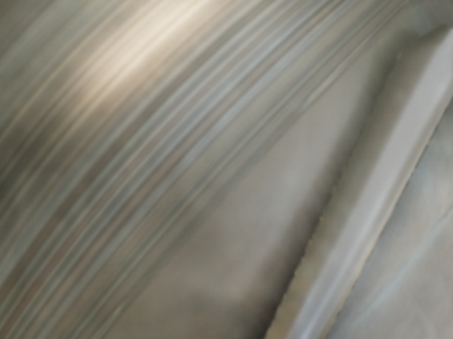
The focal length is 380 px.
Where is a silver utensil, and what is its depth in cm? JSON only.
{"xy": [325, 261], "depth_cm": 6.9}
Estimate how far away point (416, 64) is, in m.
0.076
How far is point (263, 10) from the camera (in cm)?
8.2
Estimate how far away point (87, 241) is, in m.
0.077
